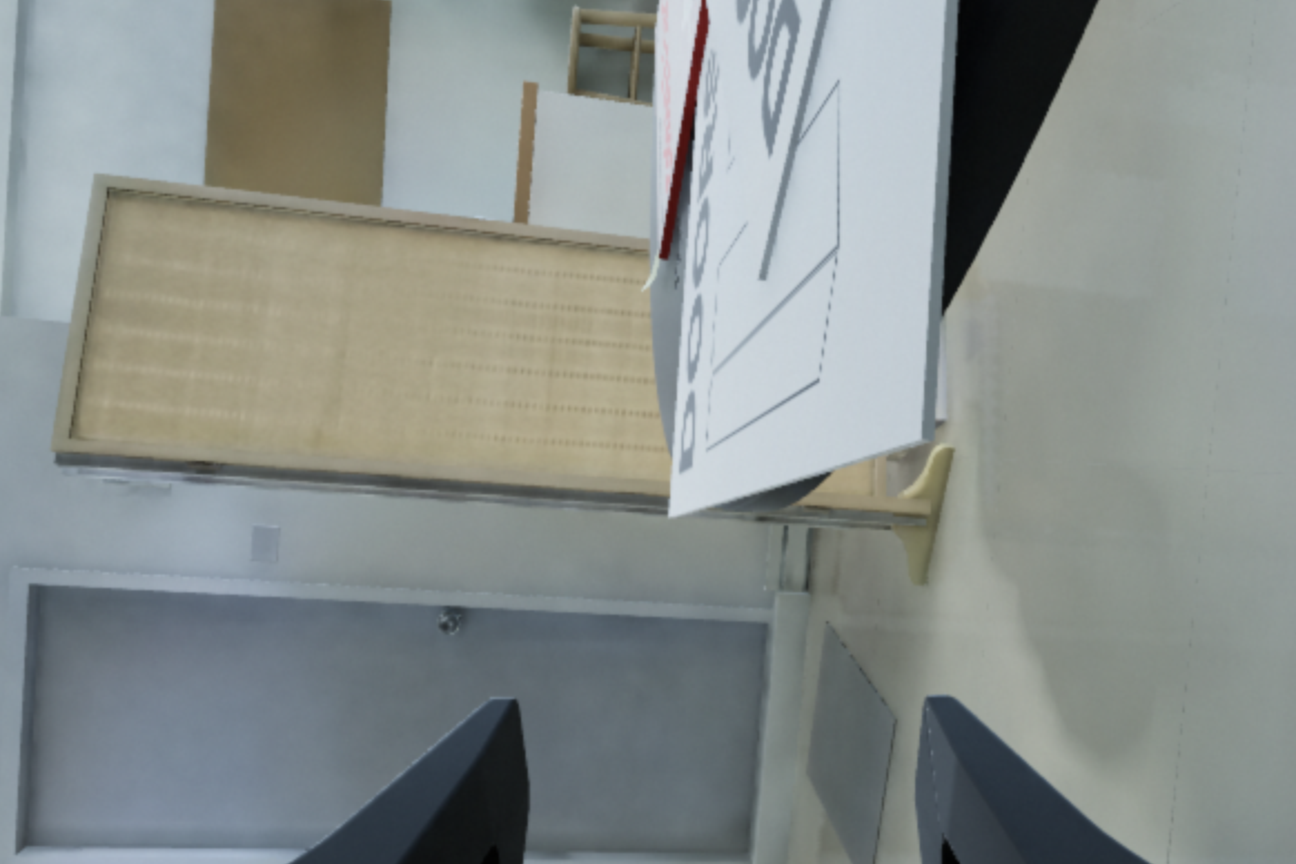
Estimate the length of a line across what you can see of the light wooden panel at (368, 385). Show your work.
True span ≈ 52.5 cm
Edge pixels: (357, 496), (386, 207)
Span in the image = √((386 − 357)² + (496 − 207)²) = 290 px
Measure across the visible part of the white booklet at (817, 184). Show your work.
True span ≈ 10.1 cm
Edge pixels: (801, 480), (828, 11)
Span in the image = √((828 − 801)² + (480 − 11)²) = 470 px
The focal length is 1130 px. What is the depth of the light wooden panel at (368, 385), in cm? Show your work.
Distance from the camera = focal length × true span ÷ span in the image = 1130 × 52.5 ÷ 290 = 204.6 cm
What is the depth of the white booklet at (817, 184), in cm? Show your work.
Distance from the camera = focal length × true span ÷ span in the image = 1130 × 10.1 ÷ 470 = 24.3 cm
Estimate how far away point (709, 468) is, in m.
0.359
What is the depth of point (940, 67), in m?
0.167
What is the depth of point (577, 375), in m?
2.063
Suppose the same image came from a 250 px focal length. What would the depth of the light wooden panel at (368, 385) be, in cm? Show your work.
Distance from the camera = focal length × true span ÷ span in the image = 250 × 52.5 ÷ 290 = 45.3 cm
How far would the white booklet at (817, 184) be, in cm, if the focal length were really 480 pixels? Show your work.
Distance from the camera = focal length × true span ÷ span in the image = 480 × 10.1 ÷ 470 = 10.3 cm
